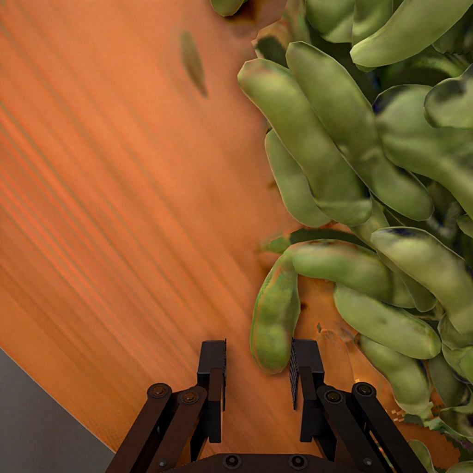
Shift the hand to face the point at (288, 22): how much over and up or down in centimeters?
right 0.6, then up 10.9
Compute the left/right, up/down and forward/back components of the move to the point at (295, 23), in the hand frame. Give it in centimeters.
right 0.8, then up 10.9, then forward 0.7
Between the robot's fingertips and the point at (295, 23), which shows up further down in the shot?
the robot's fingertips
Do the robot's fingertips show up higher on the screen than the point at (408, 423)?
yes
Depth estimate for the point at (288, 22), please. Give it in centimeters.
13.5
